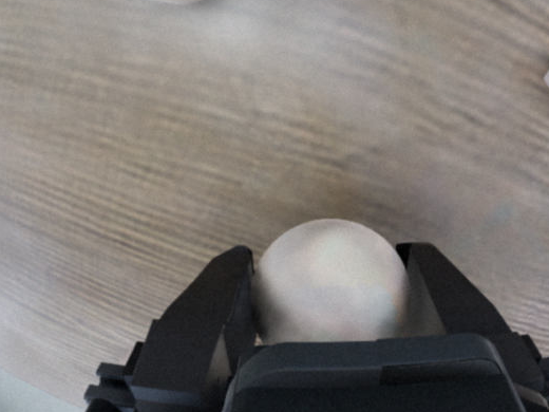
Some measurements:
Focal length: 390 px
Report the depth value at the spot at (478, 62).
10.8cm

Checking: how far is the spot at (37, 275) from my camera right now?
16.7cm

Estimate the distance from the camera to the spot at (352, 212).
13.6cm

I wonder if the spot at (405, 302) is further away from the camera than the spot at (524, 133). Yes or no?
No

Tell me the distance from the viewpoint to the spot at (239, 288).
8.1cm

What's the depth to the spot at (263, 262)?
9.1cm

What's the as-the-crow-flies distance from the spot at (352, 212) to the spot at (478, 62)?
6.9cm

